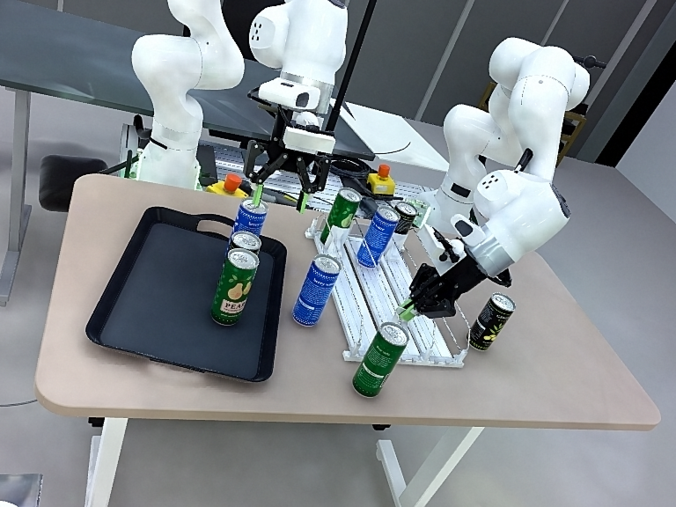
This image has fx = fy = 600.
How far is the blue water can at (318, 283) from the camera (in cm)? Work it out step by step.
Real size ≈ 13.7 cm
Opposite edges: (301, 324), (330, 256)
Apparent size = √((330 - 301)² + (324 - 256)²) = 74 px
Depth = focal length × real size / apparent size = 600 × 13.7 / 74 = 111.1 cm
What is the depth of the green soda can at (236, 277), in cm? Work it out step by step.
Real size ≈ 13.6 cm
Opposite edges: (221, 324), (246, 249)
Apparent size = √((246 - 221)² + (324 - 249)²) = 79 px
Depth = focal length × real size / apparent size = 600 × 13.6 / 79 = 103.3 cm
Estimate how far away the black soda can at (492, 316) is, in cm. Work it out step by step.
Real size ≈ 12.6 cm
Opposite edges: (473, 347), (507, 295)
Apparent size = √((507 - 473)² + (347 - 295)²) = 62 px
Depth = focal length × real size / apparent size = 600 × 12.6 / 62 = 121.9 cm
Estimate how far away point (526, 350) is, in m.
1.272
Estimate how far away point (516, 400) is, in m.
1.130
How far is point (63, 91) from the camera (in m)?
1.572
